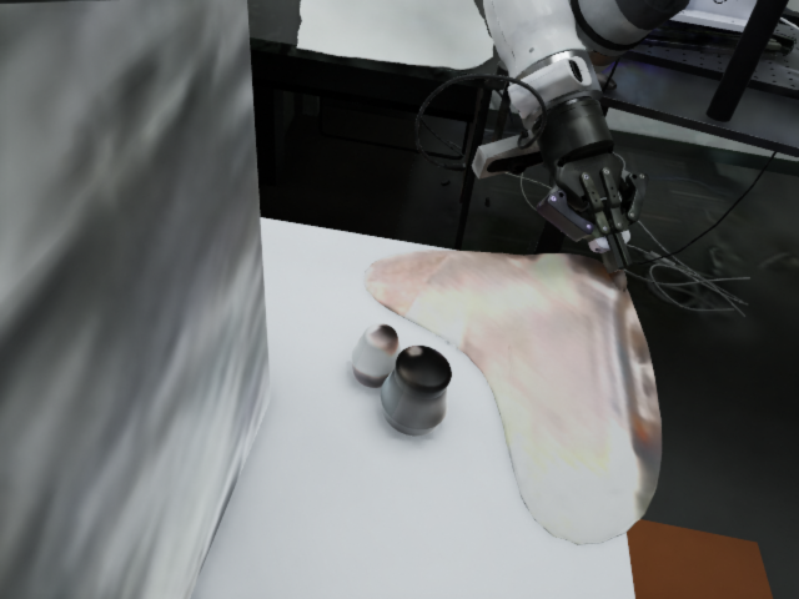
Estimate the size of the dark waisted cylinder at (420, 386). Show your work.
Real size ~ 7.6 cm
Opposite edges: (398, 431), (438, 352)
Apparent size = sqrt((438 - 398)**2 + (431 - 352)**2) = 89 px
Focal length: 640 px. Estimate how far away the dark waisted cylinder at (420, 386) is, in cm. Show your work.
Depth = focal length * real size / apparent size = 640 * 7.6 / 89 = 54.7 cm
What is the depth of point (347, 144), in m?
2.129
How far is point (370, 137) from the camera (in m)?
2.174
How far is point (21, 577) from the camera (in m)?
0.223
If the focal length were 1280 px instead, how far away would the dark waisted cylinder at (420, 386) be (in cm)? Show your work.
Depth = focal length * real size / apparent size = 1280 * 7.6 / 89 = 109.3 cm
